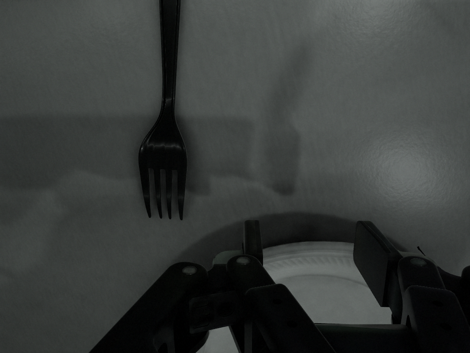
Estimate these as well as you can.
fingertips to the black fork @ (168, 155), forward component along the gripper's pointing direction only?
3.4 cm.
fingertips to point (357, 286), forward component along the gripper's pointing direction only?
4.8 cm.
fingertips to point (339, 277), forward component along the gripper's pointing direction only?
4.7 cm.
